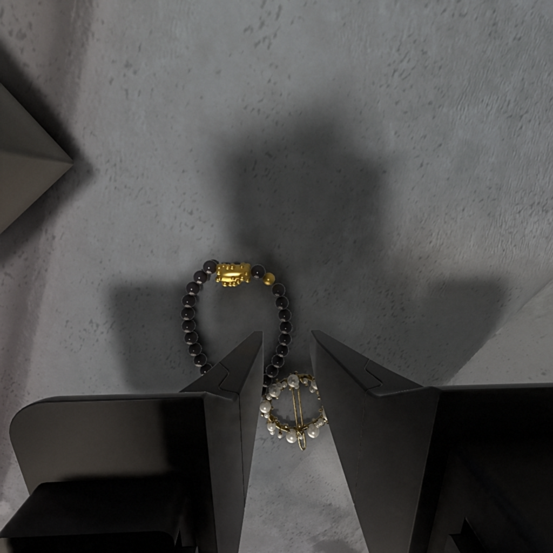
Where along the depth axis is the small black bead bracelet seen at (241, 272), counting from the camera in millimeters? around 108 millimetres
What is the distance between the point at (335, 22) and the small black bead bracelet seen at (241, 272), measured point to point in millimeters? around 100 millimetres
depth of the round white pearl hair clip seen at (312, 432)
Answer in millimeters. around 136 millimetres
